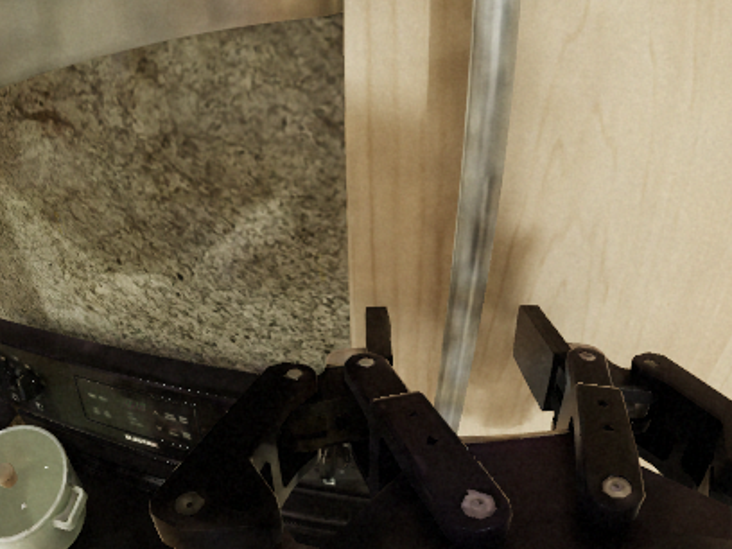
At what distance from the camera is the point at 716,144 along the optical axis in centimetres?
12.7

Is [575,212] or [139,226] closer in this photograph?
[575,212]

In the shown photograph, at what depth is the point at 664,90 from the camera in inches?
4.82

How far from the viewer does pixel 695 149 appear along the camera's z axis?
0.130 metres

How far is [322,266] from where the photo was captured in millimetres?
556

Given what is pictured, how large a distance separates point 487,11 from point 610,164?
0.075 metres

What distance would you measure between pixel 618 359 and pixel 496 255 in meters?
0.081

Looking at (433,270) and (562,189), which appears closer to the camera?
(562,189)

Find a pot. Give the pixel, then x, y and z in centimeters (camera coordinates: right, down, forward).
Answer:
(6, 467), at (-61.6, 33.4, 59.6)

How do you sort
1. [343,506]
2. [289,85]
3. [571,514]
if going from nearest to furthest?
[571,514] < [289,85] < [343,506]

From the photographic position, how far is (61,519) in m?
0.591

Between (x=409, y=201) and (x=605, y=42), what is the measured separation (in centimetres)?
8.5

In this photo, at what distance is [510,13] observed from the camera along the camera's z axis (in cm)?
9.4

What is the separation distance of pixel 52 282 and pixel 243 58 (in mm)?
524

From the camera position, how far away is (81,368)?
634 millimetres

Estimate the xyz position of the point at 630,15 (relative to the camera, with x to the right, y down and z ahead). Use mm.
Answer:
(80, -78, 112)

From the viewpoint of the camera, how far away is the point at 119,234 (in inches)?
22.98

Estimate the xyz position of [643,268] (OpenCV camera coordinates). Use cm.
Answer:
(10.7, -0.2, 16.0)
